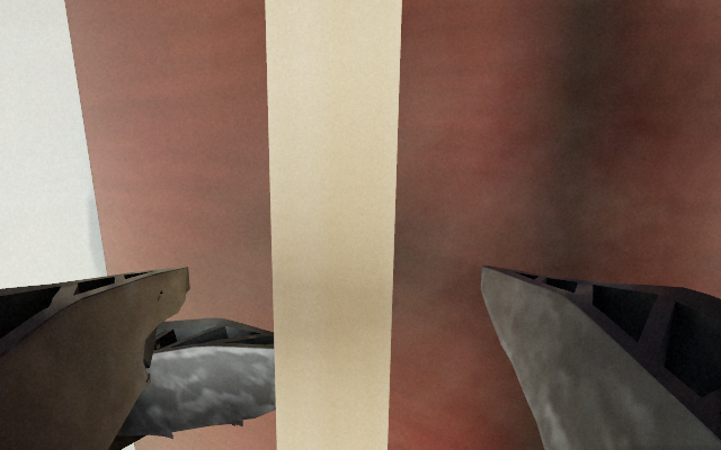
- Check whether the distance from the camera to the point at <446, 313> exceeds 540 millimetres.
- no
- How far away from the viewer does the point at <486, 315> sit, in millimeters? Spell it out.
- two hundred seventy-four millimetres
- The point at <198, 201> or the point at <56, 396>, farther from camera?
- the point at <198, 201>
